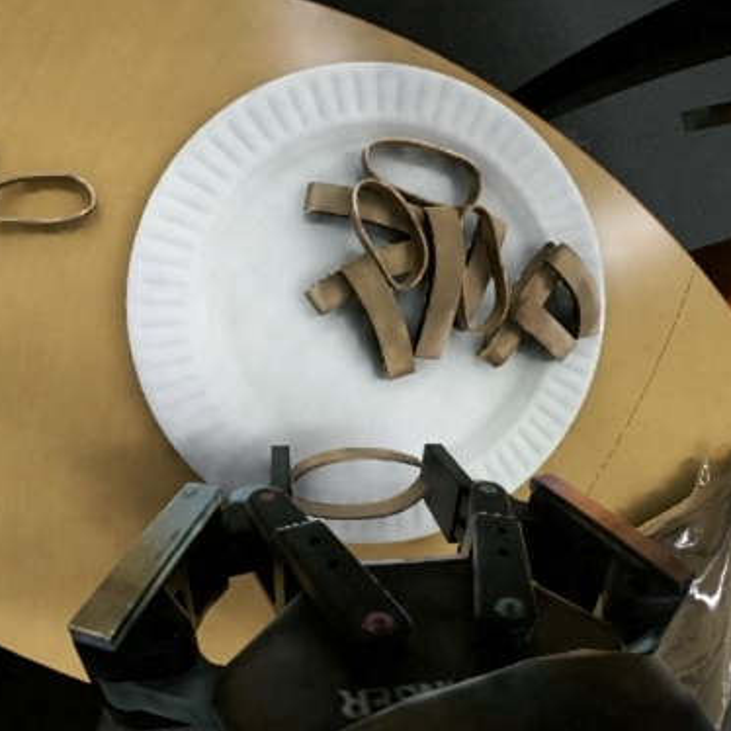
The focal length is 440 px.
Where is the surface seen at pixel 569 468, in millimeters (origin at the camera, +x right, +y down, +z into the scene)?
(126, 56, 246)

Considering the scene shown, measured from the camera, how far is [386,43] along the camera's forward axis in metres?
0.176

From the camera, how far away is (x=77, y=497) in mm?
194

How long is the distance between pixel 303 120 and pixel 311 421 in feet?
0.450

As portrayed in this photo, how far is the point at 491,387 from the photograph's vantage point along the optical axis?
0.221 m

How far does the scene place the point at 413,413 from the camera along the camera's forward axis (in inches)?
8.53

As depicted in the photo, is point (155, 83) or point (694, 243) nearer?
point (155, 83)

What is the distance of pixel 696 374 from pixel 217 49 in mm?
336

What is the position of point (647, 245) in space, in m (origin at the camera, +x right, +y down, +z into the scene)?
(0.167, -0.078, 0.223)

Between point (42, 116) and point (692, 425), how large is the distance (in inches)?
16.95

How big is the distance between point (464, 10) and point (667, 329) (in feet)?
3.404

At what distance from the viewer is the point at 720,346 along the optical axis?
9.89 inches

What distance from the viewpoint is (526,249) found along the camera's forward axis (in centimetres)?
20.7

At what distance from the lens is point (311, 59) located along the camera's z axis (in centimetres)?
17.2

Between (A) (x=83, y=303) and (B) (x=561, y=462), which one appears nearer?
(A) (x=83, y=303)

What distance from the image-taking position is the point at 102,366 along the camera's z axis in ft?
0.604
